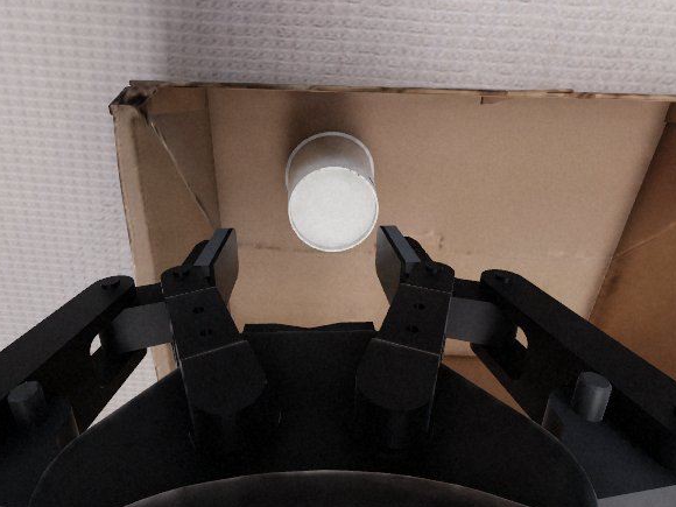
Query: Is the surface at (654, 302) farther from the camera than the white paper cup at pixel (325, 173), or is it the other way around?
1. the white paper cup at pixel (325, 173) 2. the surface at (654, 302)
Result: 2. the surface at (654, 302)
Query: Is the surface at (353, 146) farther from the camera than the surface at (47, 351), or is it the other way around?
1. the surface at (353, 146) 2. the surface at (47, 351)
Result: 1. the surface at (353, 146)
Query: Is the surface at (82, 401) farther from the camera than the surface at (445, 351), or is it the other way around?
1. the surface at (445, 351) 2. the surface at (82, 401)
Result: 1. the surface at (445, 351)
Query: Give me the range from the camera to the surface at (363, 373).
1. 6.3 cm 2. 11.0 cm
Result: 1. 6.3 cm
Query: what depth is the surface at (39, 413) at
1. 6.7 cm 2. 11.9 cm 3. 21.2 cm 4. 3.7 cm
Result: 1. 6.7 cm
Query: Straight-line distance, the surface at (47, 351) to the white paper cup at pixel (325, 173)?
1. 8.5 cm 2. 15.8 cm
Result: 2. 15.8 cm
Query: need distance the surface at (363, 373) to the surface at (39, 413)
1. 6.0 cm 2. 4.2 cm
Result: 1. 6.0 cm
